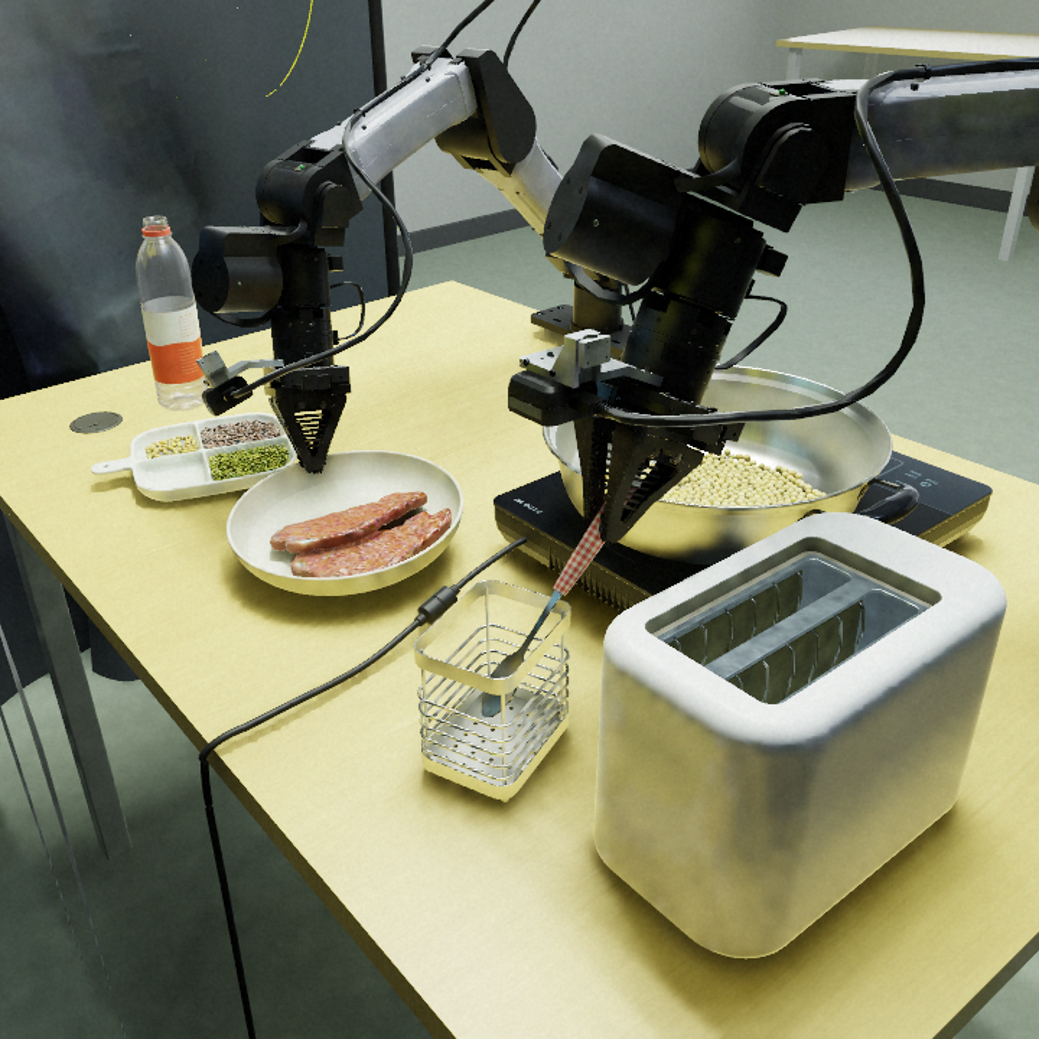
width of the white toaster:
27.1 cm
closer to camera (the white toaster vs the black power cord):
the white toaster
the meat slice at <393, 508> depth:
94.0 cm
